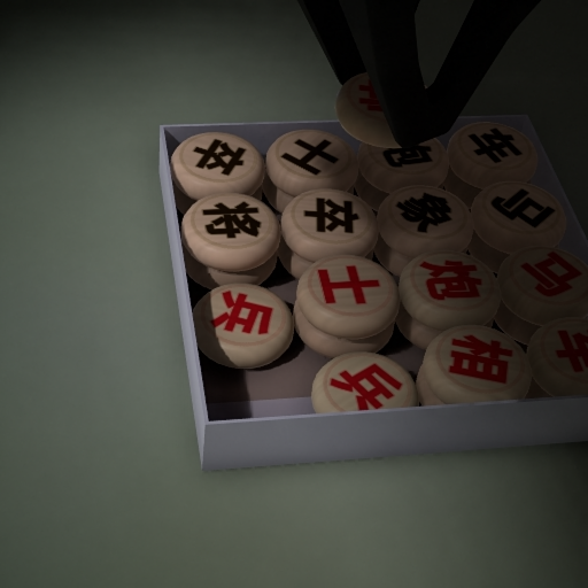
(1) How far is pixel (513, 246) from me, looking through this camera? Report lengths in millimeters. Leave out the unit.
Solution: 349
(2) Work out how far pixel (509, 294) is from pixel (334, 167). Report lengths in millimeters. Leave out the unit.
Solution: 64
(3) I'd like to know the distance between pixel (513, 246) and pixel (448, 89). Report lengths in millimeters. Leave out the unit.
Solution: 59
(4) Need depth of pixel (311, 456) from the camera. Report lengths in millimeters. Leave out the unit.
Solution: 307
